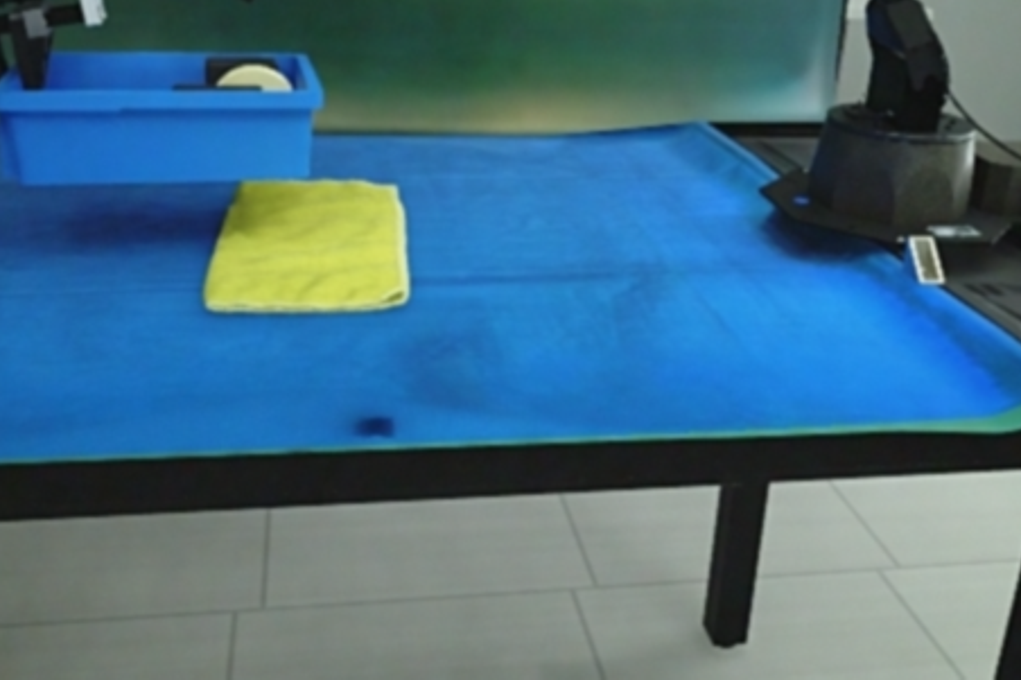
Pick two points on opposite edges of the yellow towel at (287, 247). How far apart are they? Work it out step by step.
Physical size ≈ 14.8 cm
Opposite edges: (214, 247), (403, 247)
Size in the image = 403 − 214 = 189 px
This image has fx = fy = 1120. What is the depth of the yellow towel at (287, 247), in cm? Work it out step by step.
Distance from the camera = focal length × physical size ÷ size in the image = 1120 × 14.8 ÷ 189 = 87.7 cm
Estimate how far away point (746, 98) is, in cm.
134.3
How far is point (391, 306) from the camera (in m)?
0.804
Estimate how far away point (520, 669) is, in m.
1.533
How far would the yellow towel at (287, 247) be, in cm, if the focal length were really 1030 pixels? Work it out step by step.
Distance from the camera = focal length × physical size ÷ size in the image = 1030 × 14.8 ÷ 189 = 80.7 cm
